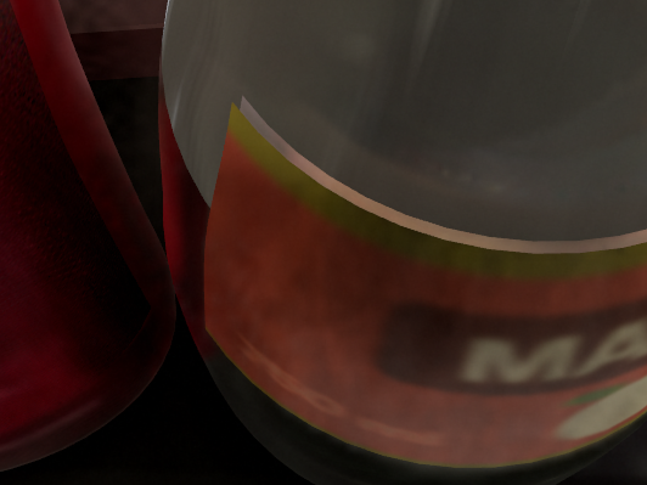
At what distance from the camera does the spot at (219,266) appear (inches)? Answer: 3.7
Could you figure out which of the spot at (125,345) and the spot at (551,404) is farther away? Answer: spot at (125,345)
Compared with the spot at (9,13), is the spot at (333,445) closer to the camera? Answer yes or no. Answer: no
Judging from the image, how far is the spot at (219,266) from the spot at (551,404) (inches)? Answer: 1.4
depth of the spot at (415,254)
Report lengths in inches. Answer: 2.8
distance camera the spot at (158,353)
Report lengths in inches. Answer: 7.3
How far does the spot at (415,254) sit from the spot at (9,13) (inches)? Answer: 1.8
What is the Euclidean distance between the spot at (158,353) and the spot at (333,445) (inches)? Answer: 3.0
